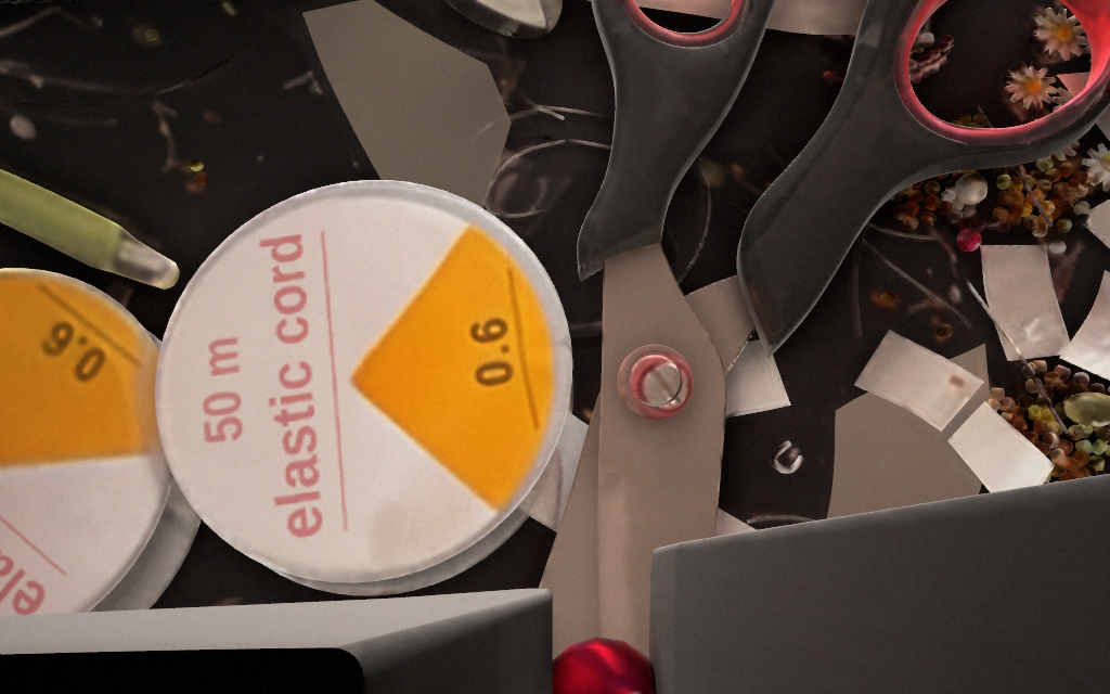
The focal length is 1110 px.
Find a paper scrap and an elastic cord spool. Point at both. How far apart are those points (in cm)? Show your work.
Paper scrap: pixel (926, 382), depth: about 17.7 cm
Elastic cord spool: pixel (374, 309), depth: about 17.4 cm
Difference across the image: about 8.8 cm
Depth difference = 17.7 - 17.4 = 0.3 cm
Straight-line distance = sqrt(difference across the image^2 + depth difference^2) = sqrt(8.8^2 + 0.3^2) = 8.8 cm
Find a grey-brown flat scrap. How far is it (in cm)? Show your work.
Location: (398, 143)
Edges: (353, 129), (484, 64)
Size in the image = sqrt((484 - 353)^2 + (129 - 64)^2) = 146 px
Physical size: about 2.6 cm
Distance from the camera = focal length * physical size / size in the image = 1110 * 2.6 / 146 = 19.8 cm
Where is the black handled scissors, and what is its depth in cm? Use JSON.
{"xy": [668, 451], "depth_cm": 16.8}
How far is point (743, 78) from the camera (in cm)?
18.4
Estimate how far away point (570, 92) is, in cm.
20.2
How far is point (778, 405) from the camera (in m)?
0.178
